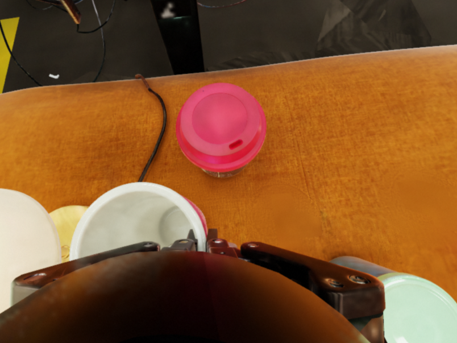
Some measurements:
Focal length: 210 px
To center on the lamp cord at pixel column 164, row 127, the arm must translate left.
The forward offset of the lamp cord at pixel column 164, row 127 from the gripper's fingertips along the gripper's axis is 16.8 centimeters.
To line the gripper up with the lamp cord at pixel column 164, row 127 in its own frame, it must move 13.5 centimeters up.
